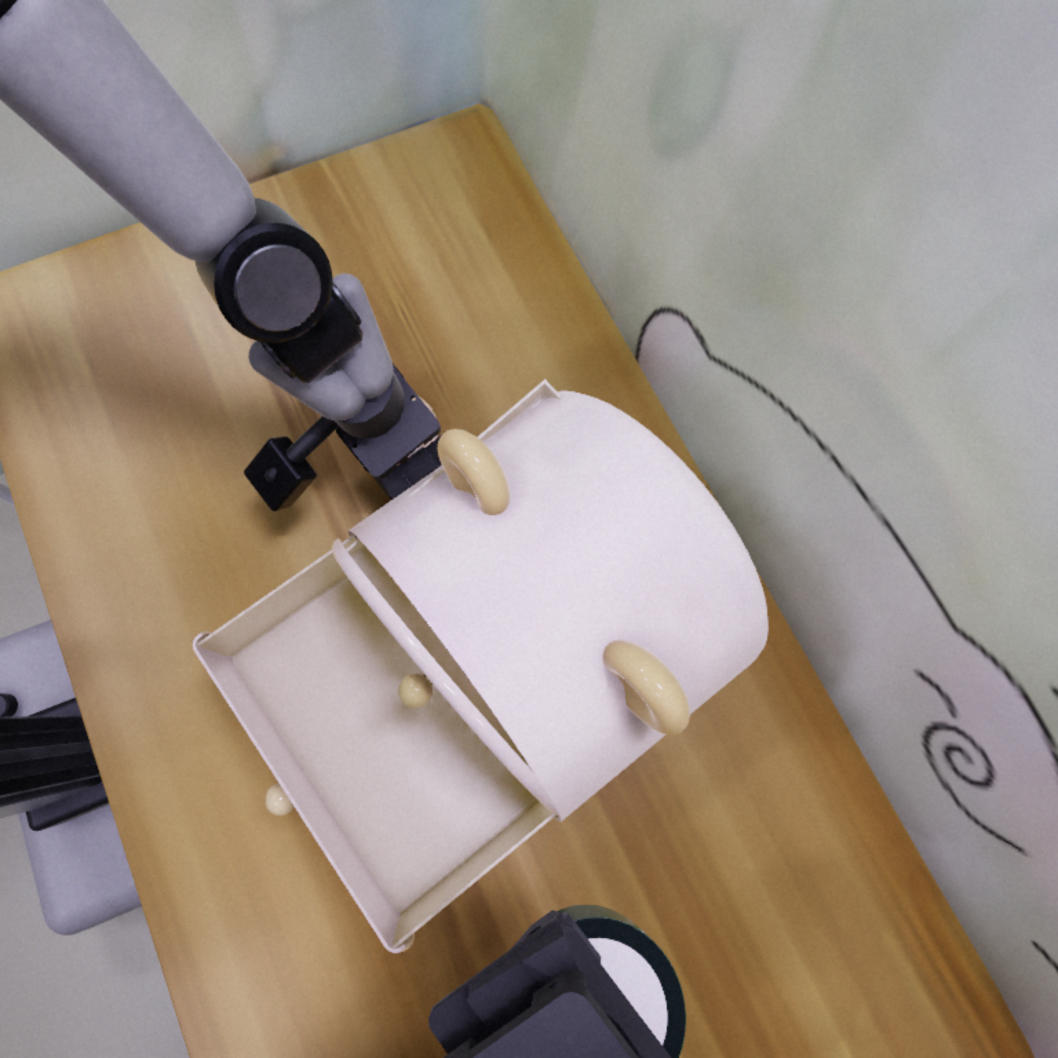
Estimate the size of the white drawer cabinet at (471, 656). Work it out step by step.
Real size ≈ 32.3 cm
Opposite edges: (278, 815), (694, 474)
Size in pixels = √((694 - 278)² + (815 - 474)²) = 538 px
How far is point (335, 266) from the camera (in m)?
0.69
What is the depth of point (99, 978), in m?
1.21
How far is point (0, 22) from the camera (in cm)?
27.2
